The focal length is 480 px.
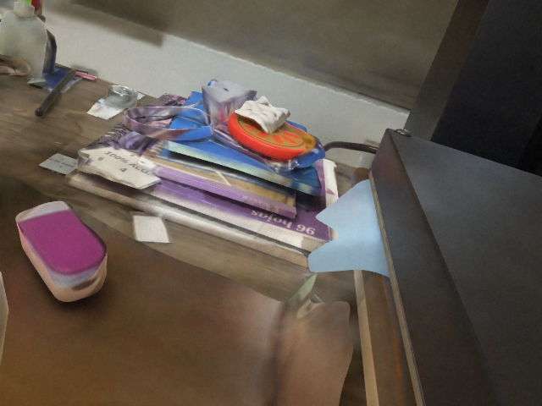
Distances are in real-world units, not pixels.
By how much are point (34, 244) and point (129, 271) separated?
68mm

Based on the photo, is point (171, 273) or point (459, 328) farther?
point (171, 273)

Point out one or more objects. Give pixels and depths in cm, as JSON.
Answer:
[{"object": "blue notebook", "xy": [208, 150], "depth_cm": 38.7}, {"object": "thin circular band", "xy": [150, 131], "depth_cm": 37.7}]

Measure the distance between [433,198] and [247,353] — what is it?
0.13m

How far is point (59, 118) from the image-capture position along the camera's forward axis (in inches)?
18.94

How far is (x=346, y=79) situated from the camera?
0.86m

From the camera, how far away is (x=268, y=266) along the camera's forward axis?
0.36 metres

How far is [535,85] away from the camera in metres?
0.40

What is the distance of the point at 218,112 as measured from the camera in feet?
1.38

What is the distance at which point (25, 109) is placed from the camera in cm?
47.5

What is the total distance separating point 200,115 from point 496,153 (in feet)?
0.87

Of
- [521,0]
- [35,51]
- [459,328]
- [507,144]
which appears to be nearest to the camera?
[459,328]

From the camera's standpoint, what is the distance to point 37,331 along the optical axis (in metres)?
0.24

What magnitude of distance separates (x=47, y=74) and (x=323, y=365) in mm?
516

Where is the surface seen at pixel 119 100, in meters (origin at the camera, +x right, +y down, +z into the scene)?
(-0.177, -0.121, 0.557)

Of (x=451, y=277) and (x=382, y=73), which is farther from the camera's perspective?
(x=382, y=73)

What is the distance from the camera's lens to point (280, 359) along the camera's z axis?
267mm

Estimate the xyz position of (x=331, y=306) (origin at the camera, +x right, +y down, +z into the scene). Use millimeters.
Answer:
(32, 56, 255)
